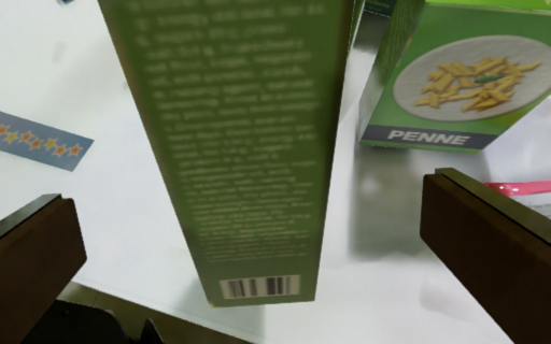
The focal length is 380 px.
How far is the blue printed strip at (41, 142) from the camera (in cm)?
31.8
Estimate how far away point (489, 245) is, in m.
0.058
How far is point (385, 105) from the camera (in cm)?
24.8
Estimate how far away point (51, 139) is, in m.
0.305
